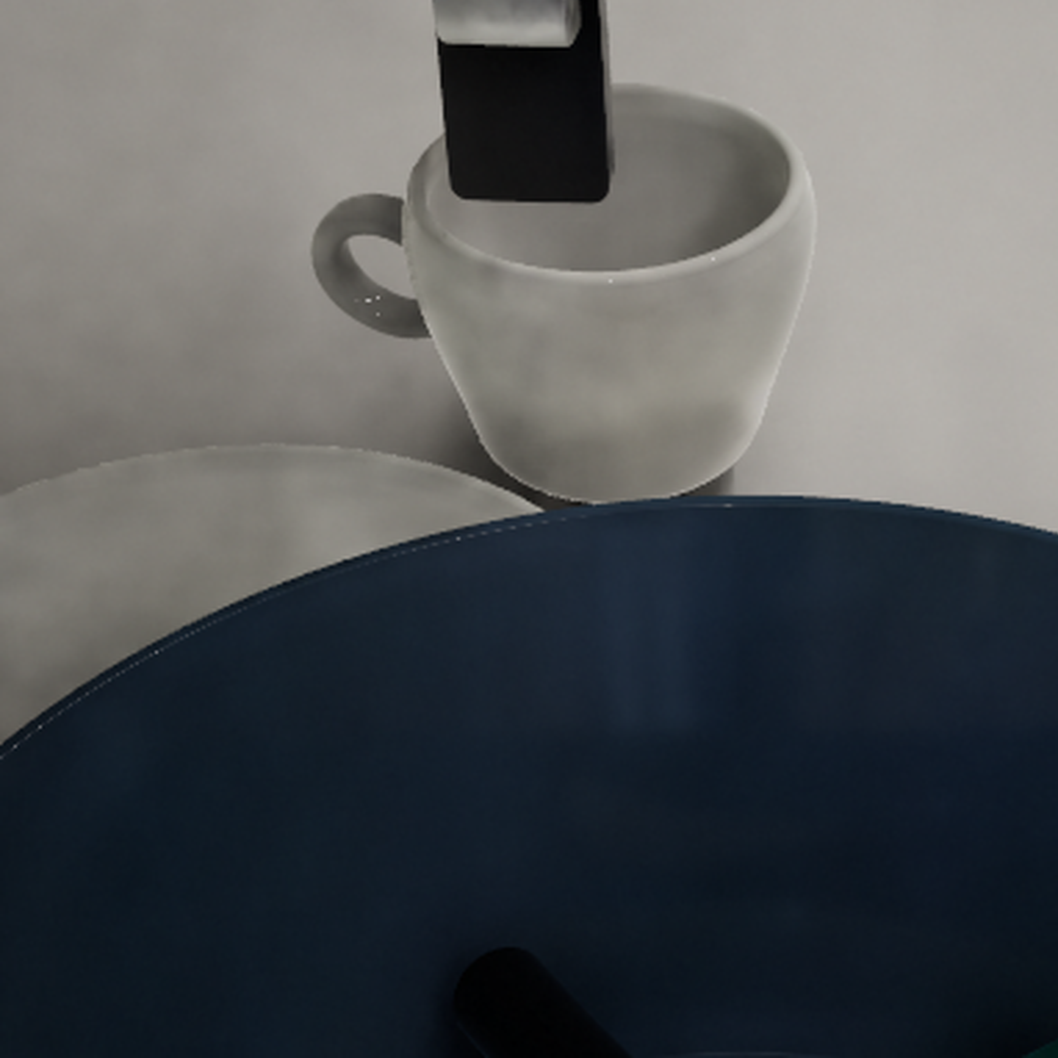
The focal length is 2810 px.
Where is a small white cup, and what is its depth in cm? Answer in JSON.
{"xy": [627, 339], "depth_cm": 41.5}
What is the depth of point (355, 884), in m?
0.328
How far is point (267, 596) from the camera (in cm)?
32.0
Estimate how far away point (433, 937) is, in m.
0.333
